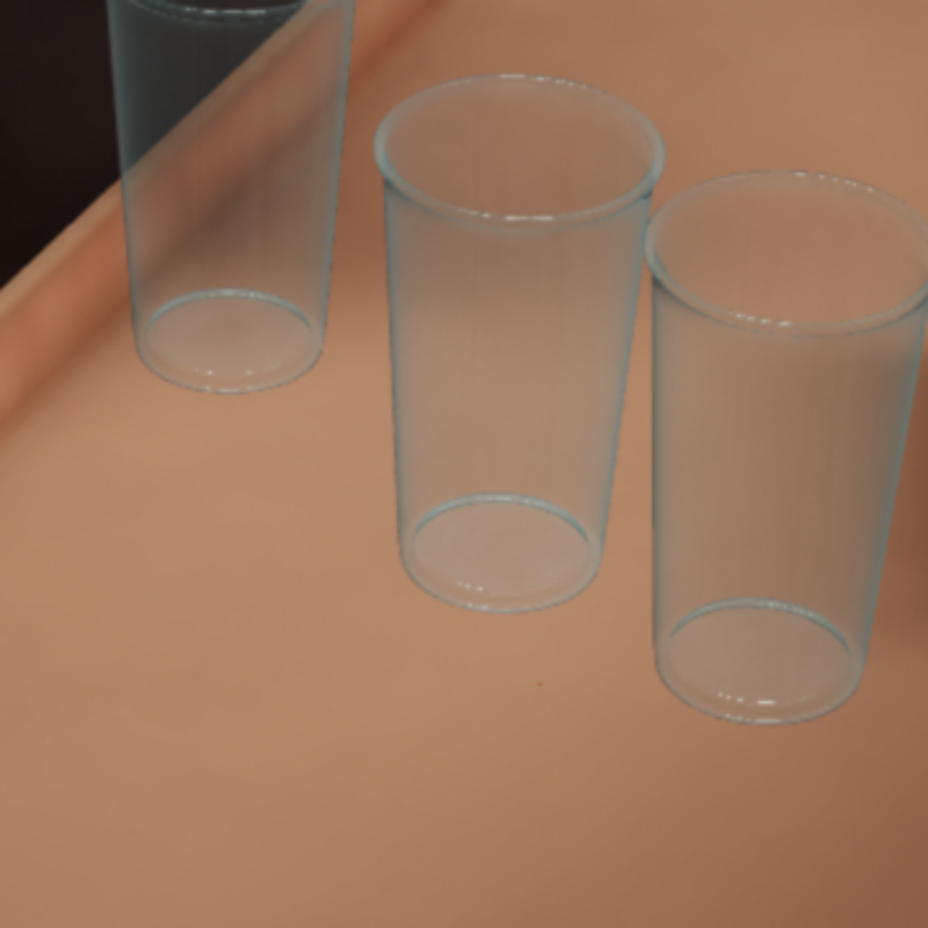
Query: Actual length of the clear cup located at column 826, row 416, please.
Result: 6.1 centimeters
Query: How far should the jaws open to grab the clear cup located at column 826, row 416?
Result: 2.7 centimeters
Query: In this picture, how far from the camera is the clear cup located at column 826, row 416?
Result: 47.2 centimeters
